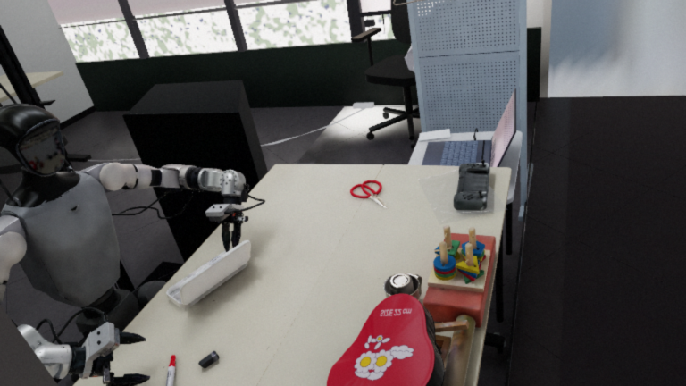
- Depth of the point at (569, 339) from the viewer? [m]
- 1.87 m.
- Find which of the red box located at (435, 299) and the clear plastic bag located at (439, 187) lies farther from the camera.
- The clear plastic bag.
- Which one is closer to the lens, the white pencil case located at (221, 267) or the dark grey remote controller located at (470, 180), in this image?
- The white pencil case.
- Compared to the point at (116, 181), how much farther from the lens is the point at (228, 88)? [m]
- 1.13 m.
- What's the depth to the red scissors located at (376, 197)? [m]
- 1.48 m.
- Tell me the distance between the dark grey remote controller located at (470, 180) and the wooden stacking toy located at (475, 286). [m]
- 0.47 m.
